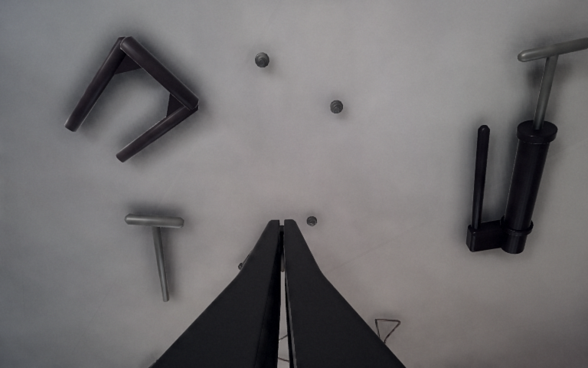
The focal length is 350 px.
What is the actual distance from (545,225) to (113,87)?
170 millimetres

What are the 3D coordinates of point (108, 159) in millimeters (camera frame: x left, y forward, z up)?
(64, 122, 8)

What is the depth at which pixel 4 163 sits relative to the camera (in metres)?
0.12

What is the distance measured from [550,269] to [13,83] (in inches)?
8.70

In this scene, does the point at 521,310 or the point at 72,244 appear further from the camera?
the point at 521,310

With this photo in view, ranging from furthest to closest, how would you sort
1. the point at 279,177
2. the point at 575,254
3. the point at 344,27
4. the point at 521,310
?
the point at 521,310
the point at 575,254
the point at 279,177
the point at 344,27

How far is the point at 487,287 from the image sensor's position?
0.552ft

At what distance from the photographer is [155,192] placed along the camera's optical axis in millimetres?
131

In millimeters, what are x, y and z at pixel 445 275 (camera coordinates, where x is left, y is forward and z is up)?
(-70, 163, -42)

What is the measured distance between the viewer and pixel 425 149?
0.12m

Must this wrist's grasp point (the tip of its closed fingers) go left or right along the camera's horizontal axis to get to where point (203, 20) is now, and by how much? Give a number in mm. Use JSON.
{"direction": "left", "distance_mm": 21}

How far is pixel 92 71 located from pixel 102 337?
14.5 cm

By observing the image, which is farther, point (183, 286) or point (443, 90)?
point (183, 286)

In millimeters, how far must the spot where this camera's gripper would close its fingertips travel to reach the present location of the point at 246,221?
30

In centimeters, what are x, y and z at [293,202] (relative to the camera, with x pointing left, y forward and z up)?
(0.0, 13.5, -0.7)

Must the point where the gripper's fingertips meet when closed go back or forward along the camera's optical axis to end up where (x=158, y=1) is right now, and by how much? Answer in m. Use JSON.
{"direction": "back", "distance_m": 0.020}

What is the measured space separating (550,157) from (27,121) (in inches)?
7.01

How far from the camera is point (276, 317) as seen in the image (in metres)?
0.10

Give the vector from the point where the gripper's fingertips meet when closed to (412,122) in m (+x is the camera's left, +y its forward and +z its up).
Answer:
(-0.043, 0.002, 0.036)

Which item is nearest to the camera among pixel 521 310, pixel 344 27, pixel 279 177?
pixel 344 27

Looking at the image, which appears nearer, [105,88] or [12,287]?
[105,88]

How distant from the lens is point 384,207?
0.452 ft

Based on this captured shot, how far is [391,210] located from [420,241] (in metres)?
0.02

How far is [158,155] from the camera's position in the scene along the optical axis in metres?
0.12

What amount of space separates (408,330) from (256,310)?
151mm

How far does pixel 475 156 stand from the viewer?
0.12 m

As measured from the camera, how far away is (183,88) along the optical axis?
0.10m
